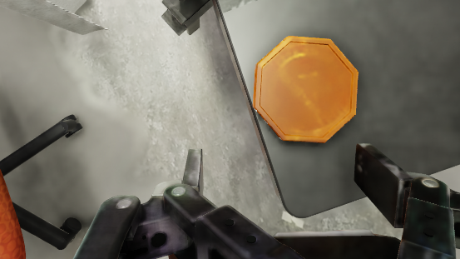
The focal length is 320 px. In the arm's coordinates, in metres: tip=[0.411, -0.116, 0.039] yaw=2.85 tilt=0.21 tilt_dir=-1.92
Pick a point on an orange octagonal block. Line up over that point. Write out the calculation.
Orange octagonal block: at (309, 107)
Spot straight below the gripper: (265, 145)
Offset right in the picture ≈ 0.026 m
Offset up in the picture ≈ 0.024 m
Picture right, in the arm's axes = (cos(yaw), sin(yaw)) = (cos(2.85), sin(2.85)) = (-0.958, 0.287)
Picture up, in the arm's axes = (-sin(yaw), cos(yaw)) = (-0.287, -0.958)
Move = offset right × picture right + offset up × picture up = 0.026 × (-0.958, 0.287) + 0.024 × (-0.287, -0.958) = (-0.032, -0.016) m
New position = tip + move = (0.411, -0.116) + (-0.032, -0.016) = (0.379, -0.132) m
Distance to move = √((-0.032)² + (-0.016)²) = 0.036 m
Lined up before the move (within 0.02 m)? 0.036 ≥ 0.02, so no
